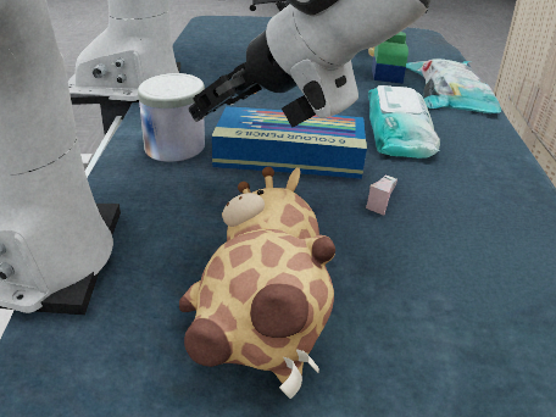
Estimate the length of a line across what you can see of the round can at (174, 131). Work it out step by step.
Actual size ≈ 9.0 cm
Edges: (142, 131), (204, 131)
Apparent size = 204 − 142 = 62 px
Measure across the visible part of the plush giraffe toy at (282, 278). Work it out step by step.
Actual size ≈ 11.1 cm
Edges: (214, 253), (333, 298)
Apparent size = √((333 − 214)² + (298 − 253)²) = 127 px
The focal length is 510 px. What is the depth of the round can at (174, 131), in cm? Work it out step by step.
Distance from the camera = focal length × actual size ÷ apparent size = 510 × 9.0 ÷ 62 = 74.0 cm
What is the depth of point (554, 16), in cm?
127.2
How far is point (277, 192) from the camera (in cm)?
50.7
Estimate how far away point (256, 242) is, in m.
0.430
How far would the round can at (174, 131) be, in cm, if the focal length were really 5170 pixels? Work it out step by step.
Distance from the camera = focal length × actual size ÷ apparent size = 5170 × 9.0 ÷ 62 = 750.5 cm
